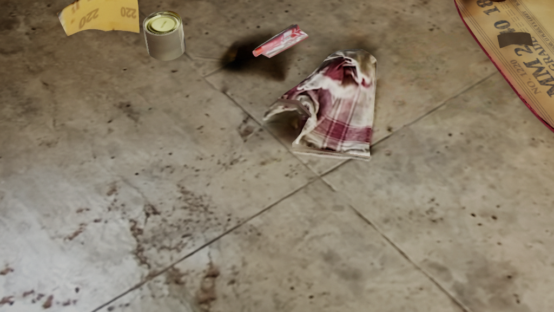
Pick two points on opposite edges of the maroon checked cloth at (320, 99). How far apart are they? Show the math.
Real size ~ 18.7 cm
Endpoints: (280, 96), (374, 104)
Apparent size = sqrt((374 - 280)**2 + (104 - 96)**2) = 94 px
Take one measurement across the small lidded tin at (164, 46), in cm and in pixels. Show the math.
Real size ~ 8.2 cm
Endpoints: (146, 49), (185, 43)
Apparent size = sqrt((185 - 146)**2 + (49 - 43)**2) = 39 px
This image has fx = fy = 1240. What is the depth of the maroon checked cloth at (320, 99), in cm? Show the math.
Distance from the camera = focal length * real size / apparent size = 1240 * 18.7 / 94 = 246.7 cm
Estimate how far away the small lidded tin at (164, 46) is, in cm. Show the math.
Distance from the camera = focal length * real size / apparent size = 1240 * 8.2 / 39 = 260.7 cm
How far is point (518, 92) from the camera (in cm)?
242.6
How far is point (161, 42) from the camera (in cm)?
254.6
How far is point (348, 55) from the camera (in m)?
2.49
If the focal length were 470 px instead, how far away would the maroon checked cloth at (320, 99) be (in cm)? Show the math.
Distance from the camera = focal length * real size / apparent size = 470 * 18.7 / 94 = 93.5 cm
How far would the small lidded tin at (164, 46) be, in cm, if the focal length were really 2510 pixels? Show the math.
Distance from the camera = focal length * real size / apparent size = 2510 * 8.2 / 39 = 527.7 cm
